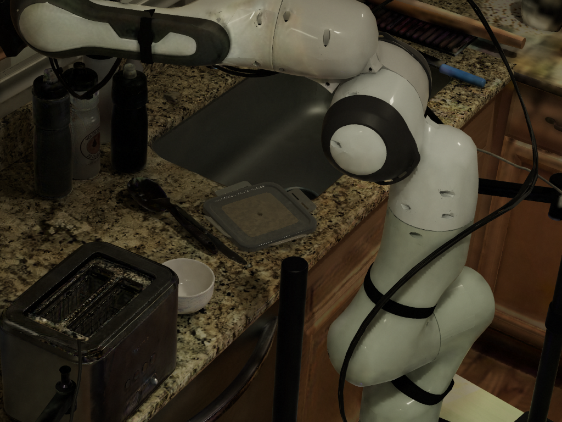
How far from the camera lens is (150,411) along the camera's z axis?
6.805 ft

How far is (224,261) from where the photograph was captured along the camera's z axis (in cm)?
239.5

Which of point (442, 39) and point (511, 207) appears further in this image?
point (442, 39)

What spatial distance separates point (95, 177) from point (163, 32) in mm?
1114

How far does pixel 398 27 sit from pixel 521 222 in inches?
23.62

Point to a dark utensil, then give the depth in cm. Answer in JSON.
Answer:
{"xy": [151, 195], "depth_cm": 253.6}

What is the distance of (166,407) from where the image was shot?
7.179ft

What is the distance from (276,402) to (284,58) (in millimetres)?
397

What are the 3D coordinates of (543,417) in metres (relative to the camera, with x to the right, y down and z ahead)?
(0.416, 0.327, 2.079)

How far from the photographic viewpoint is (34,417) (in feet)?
6.486

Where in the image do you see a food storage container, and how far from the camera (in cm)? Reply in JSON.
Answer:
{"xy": [240, 211], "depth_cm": 251.1}

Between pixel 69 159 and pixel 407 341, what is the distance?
3.356 feet

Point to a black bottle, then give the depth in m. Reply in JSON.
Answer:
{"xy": [122, 139], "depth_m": 2.555}

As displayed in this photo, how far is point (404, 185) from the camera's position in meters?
1.587

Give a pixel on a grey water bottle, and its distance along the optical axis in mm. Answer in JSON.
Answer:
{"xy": [50, 136], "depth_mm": 2435}

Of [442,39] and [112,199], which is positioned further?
[442,39]

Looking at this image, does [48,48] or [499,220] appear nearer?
[48,48]

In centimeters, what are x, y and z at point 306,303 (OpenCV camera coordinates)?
(5.0, 18.0, 255.1)

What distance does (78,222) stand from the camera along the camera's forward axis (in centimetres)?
246.1

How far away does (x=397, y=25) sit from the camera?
317.9cm

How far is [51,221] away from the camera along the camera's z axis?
245.8cm
